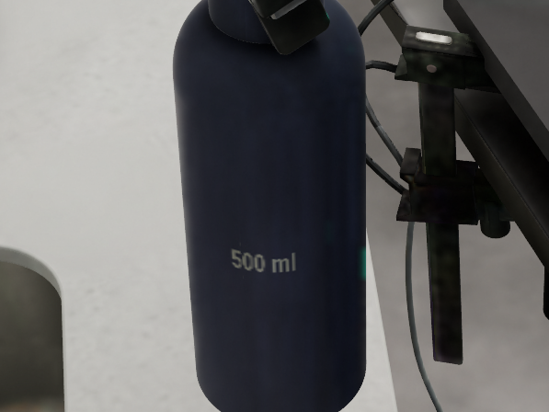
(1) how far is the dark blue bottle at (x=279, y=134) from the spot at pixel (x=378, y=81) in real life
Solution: 1724 mm.
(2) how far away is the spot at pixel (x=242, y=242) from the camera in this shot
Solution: 846 mm.
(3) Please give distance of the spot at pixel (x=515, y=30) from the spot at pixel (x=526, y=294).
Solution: 1123 mm.
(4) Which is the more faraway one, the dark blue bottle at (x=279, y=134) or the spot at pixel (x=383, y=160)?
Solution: The spot at pixel (x=383, y=160).
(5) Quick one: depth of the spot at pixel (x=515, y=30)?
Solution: 1162 mm.
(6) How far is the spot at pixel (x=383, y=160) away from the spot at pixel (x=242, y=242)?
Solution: 1587 mm.
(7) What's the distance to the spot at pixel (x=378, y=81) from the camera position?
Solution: 2524 mm.
